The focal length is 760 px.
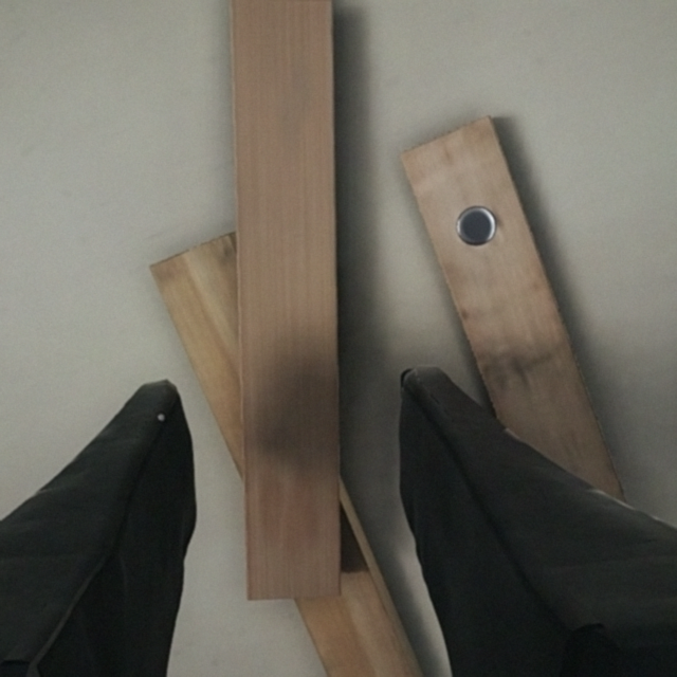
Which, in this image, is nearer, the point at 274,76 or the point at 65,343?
the point at 274,76

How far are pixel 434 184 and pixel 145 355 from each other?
6.8 centimetres

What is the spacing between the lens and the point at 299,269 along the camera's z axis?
0.447 ft

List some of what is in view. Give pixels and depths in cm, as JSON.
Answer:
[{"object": "wooden stick", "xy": [288, 408], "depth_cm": 13.9}]

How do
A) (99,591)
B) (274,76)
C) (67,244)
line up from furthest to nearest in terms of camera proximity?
(67,244), (274,76), (99,591)

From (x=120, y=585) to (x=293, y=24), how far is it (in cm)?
9.8

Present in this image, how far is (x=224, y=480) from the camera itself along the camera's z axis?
161 mm

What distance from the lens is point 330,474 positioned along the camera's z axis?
0.463ft

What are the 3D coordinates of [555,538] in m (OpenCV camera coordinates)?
(0.020, 0.019, 0.071)

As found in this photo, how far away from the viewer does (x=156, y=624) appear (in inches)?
3.60

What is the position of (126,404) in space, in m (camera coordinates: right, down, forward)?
(-0.030, 0.009, 0.106)

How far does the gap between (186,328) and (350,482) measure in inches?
1.82

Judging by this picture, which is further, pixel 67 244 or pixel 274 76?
pixel 67 244

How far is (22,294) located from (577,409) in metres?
0.11

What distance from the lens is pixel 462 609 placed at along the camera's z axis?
91mm

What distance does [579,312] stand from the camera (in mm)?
145

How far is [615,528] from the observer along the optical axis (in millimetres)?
72

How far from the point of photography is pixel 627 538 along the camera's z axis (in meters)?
0.07
